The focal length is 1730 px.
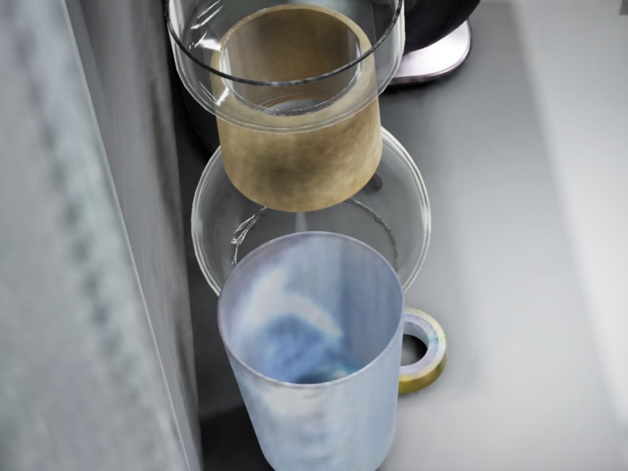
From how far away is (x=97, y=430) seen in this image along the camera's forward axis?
2.437 ft

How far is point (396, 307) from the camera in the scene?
2.734 feet

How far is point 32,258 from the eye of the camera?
2.103ft

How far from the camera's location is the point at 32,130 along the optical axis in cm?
58.5

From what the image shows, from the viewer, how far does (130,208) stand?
2.189ft

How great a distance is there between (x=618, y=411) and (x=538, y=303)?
80 millimetres

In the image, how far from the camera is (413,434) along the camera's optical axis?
908mm

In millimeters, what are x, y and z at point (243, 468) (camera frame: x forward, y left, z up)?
(903, 37, -122)

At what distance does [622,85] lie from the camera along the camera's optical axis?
40.98 inches

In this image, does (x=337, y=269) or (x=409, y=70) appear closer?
(x=337, y=269)

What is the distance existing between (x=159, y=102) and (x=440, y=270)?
18.3 centimetres

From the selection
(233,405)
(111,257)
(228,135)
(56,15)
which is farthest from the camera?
(233,405)

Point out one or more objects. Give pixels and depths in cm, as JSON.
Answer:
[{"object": "small yellow tape roll", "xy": [426, 370], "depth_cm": 91.6}, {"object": "translucent blue cup", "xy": [316, 310], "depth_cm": 88.7}]

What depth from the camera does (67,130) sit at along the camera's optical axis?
586 mm

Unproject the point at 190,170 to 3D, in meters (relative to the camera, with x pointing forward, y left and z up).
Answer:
(1.026, 0.073, 0.038)

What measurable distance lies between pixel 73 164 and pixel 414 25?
40.5cm

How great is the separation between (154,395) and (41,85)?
198 mm

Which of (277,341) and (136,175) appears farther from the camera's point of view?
(277,341)
